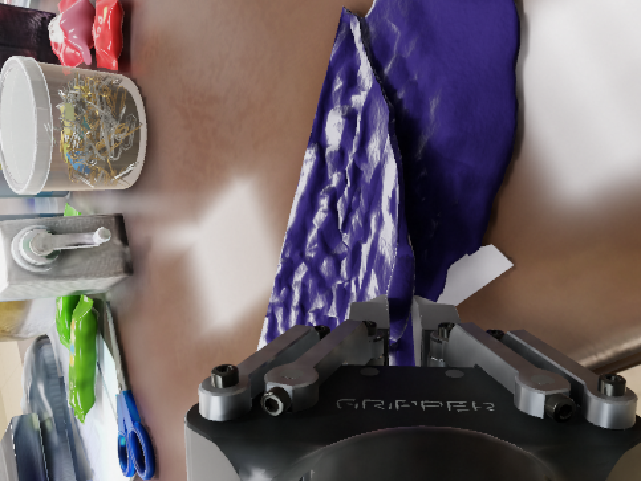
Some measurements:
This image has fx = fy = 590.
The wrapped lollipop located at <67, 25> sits 50.5cm from the camera.
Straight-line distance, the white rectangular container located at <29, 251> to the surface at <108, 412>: 18.7cm.
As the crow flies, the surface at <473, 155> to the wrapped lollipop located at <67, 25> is 40.3cm.
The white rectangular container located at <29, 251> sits 45.4cm from the camera.
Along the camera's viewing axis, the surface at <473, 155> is 23.5cm out.
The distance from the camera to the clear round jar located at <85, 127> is 43.7cm.
